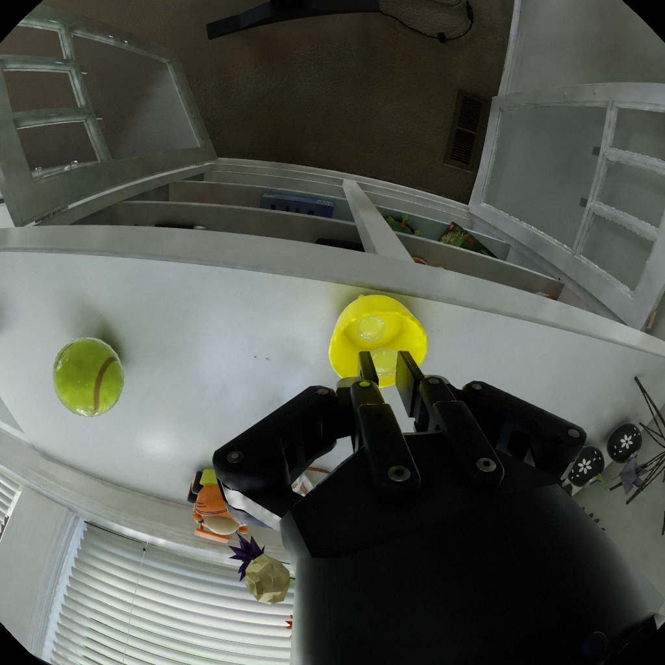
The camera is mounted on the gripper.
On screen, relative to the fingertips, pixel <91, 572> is lower.
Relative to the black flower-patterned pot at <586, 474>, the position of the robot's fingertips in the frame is higher.
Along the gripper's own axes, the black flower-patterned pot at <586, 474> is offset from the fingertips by 14 inches to the right, 9 inches down and 2 inches forward.
